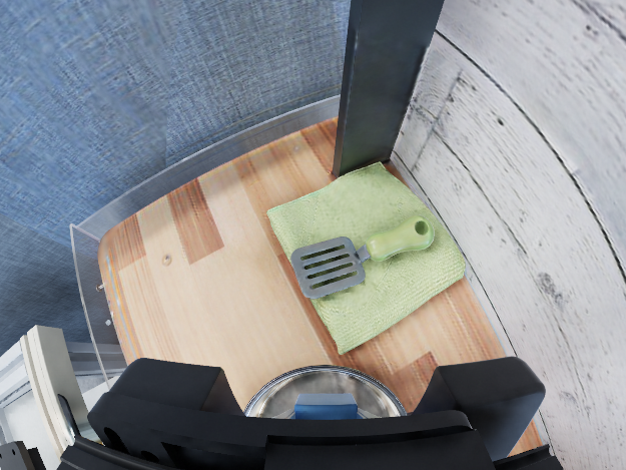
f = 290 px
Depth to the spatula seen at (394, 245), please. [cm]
Roughly 17.4 cm.
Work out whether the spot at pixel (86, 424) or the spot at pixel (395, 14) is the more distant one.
The spot at pixel (86, 424).
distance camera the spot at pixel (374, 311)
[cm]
Roughly 17.6 cm.
